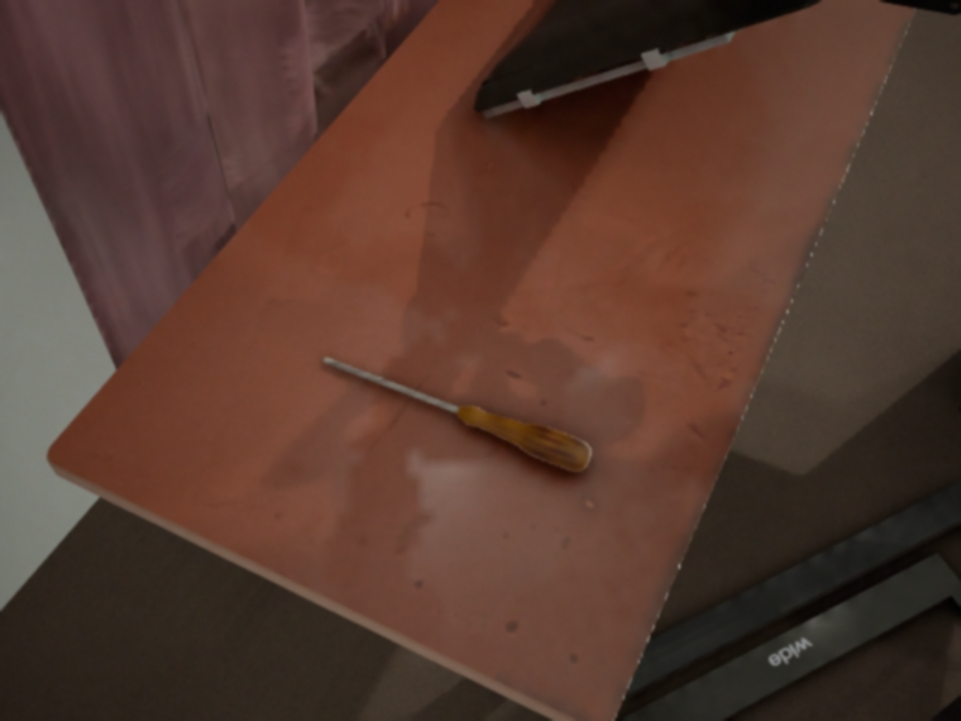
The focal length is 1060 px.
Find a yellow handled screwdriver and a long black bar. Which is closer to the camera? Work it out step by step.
Yellow handled screwdriver: at (548, 443), depth ≈ 74.5 cm
Long black bar: at (709, 631), depth ≈ 116.6 cm
Comparison: 74.5 < 116.6
Closer: yellow handled screwdriver
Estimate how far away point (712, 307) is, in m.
0.850
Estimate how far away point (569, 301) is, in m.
0.850
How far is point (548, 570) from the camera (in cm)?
71.4
